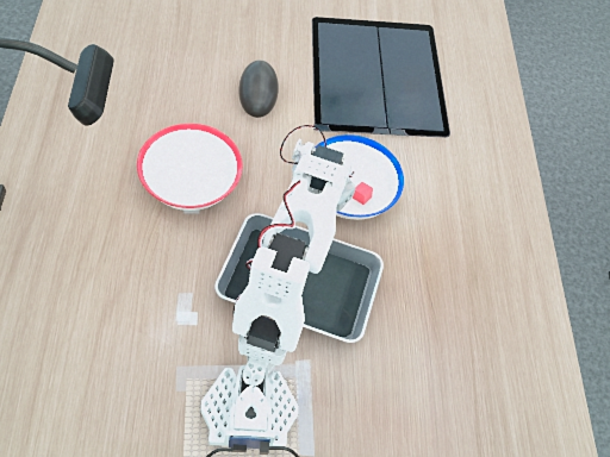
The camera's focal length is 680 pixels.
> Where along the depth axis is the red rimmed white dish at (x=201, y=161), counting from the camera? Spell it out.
Nine hundred seventy-two millimetres
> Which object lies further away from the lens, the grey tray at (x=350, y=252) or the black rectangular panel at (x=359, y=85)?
The black rectangular panel
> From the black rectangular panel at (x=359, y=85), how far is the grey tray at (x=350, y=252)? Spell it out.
Three hundred twenty millimetres
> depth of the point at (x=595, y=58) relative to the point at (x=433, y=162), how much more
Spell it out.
One thousand two hundred ninety-three millimetres
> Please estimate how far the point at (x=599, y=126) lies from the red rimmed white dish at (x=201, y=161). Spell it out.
One thousand six hundred seventeen millimetres
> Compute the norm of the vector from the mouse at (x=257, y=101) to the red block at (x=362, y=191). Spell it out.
Two hundred fifteen millimetres
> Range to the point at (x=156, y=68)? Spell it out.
One thousand sixty-three millimetres
